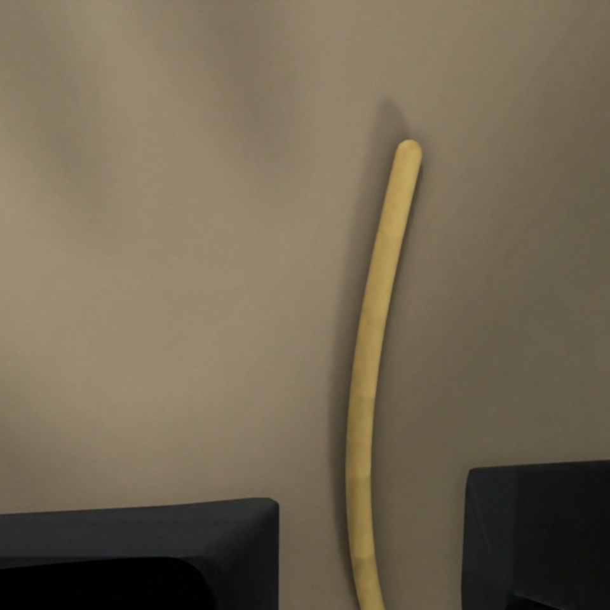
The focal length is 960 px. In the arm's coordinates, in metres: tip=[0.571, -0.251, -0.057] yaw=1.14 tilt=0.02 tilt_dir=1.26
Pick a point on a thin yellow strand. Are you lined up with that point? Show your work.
Thin yellow strand: pixel (396, 226)
Where the gripper would land: (340, 471)
Error right in the picture ≈ 0.005 m
Error up in the picture ≈ 0.029 m
Picture right, in the arm's axes = (cos(yaw), sin(yaw)) = (cos(1.14), sin(1.14)) = (0.418, 0.909)
Picture up, in the arm's axes = (-sin(yaw), cos(yaw)) = (-0.909, 0.418)
Move = error right × picture right + error up × picture up = 0.005 × (0.418, 0.909) + 0.029 × (-0.909, 0.418) = (-0.024, 0.017) m
New position = tip + move = (0.571, -0.251) + (-0.024, 0.017) = (0.547, -0.234) m
Distance to move = √((-0.024)² + 0.017²) = 0.029 m
Lined up (within 0.02 m)? 0.029 ≥ 0.02, so no
